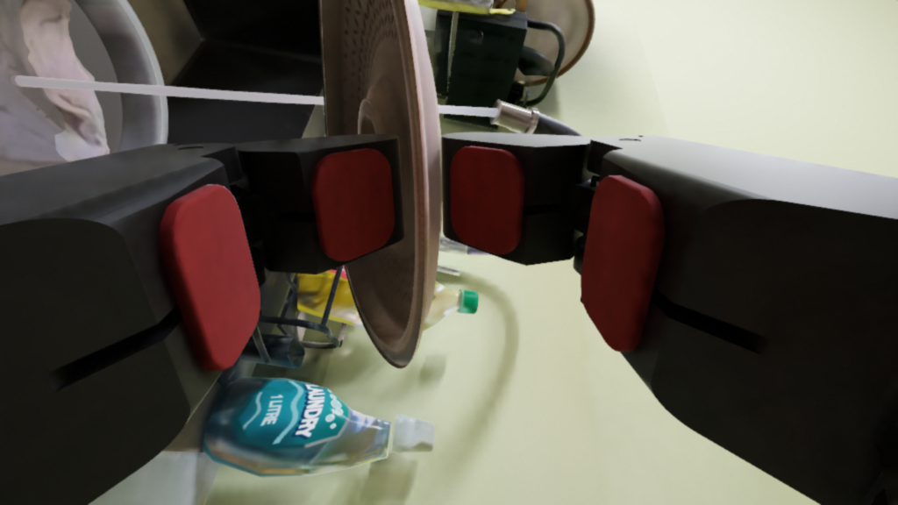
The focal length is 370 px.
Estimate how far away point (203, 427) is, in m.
0.406
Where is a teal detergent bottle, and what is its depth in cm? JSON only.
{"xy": [258, 424], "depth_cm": 40.9}
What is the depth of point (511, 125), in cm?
33.7
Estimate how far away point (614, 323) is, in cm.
7.5
